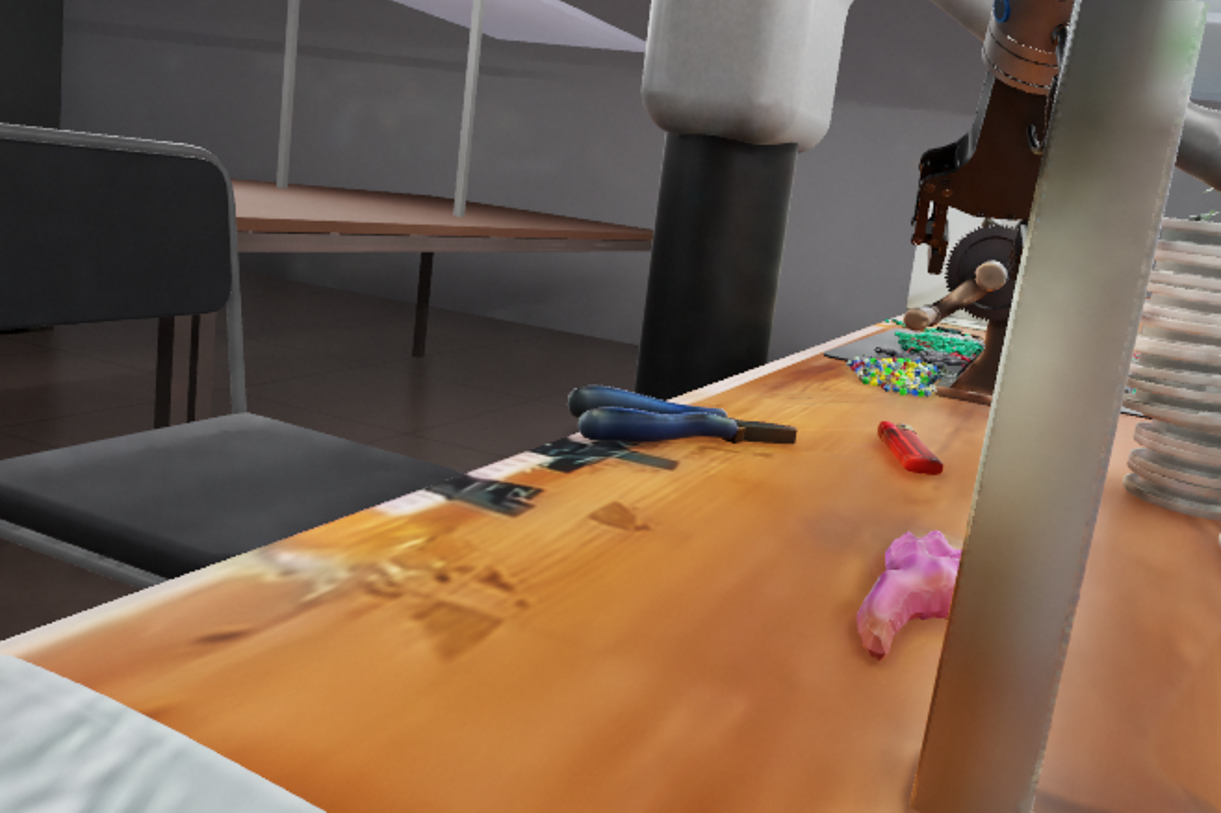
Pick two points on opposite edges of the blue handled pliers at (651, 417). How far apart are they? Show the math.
Actual size ≈ 12.6 cm
Endpoints: (569, 410), (797, 430)
Size in pixels = √((797 - 569)² + (430 - 410)²) = 229 px
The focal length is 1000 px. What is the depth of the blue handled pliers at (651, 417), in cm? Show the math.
Depth = focal length × actual size / size in pixels = 1000 × 12.6 / 229 = 55.0 cm
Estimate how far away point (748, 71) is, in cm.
86.0
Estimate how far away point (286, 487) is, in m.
1.21
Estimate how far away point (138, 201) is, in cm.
131.4
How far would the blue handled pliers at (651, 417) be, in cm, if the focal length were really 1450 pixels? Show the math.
Depth = focal length × actual size / size in pixels = 1450 × 12.6 / 229 = 79.8 cm
